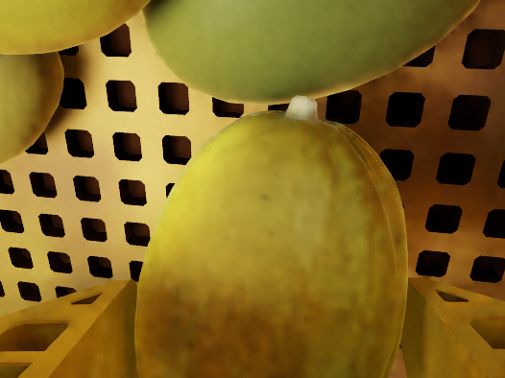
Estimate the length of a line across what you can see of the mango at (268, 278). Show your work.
Real size ≈ 5.1 cm
Opposite edges: (139, 278), (408, 278)
Size in pixels = 408 - 139 = 269 px
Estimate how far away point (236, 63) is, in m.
0.080
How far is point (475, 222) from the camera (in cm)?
13.4
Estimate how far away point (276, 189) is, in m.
0.064
